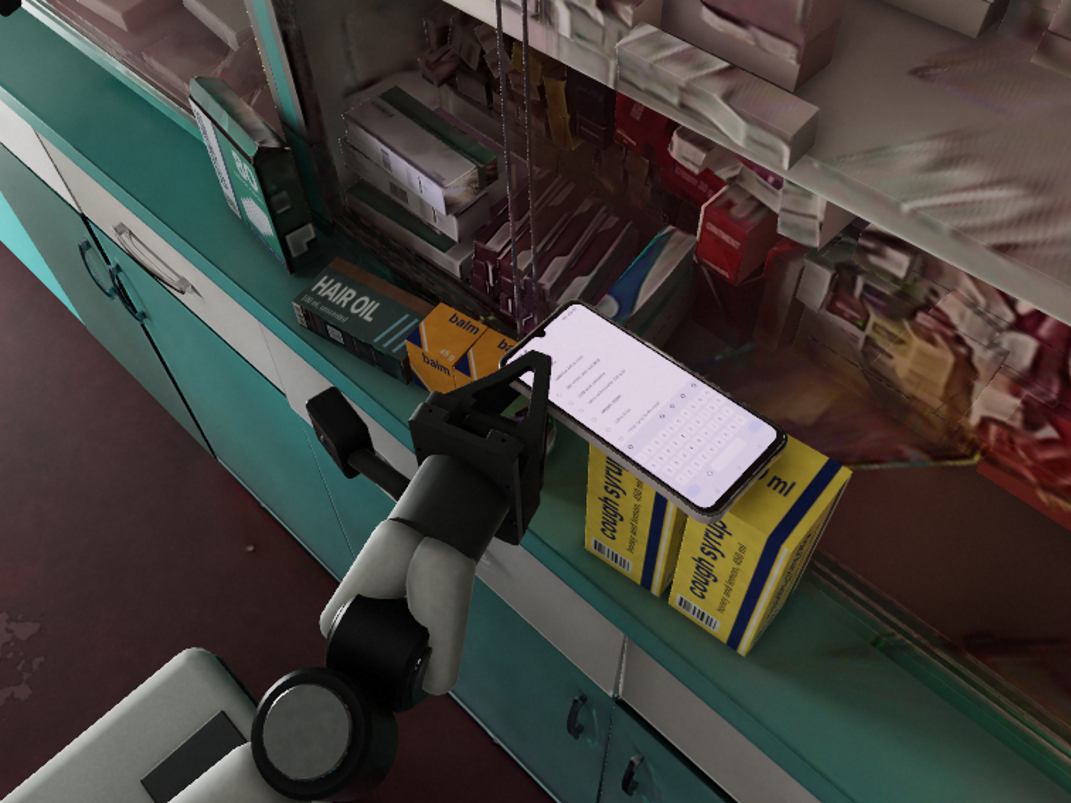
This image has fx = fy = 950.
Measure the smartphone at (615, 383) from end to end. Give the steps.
True size ~ 16.6 cm
Endpoints: (537, 326), (752, 484)
Apparent size = sqrt((752 - 537)**2 + (484 - 326)**2) = 267 px
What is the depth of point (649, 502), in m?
0.62
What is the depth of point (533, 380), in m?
0.58
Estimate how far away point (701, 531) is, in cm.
59.8
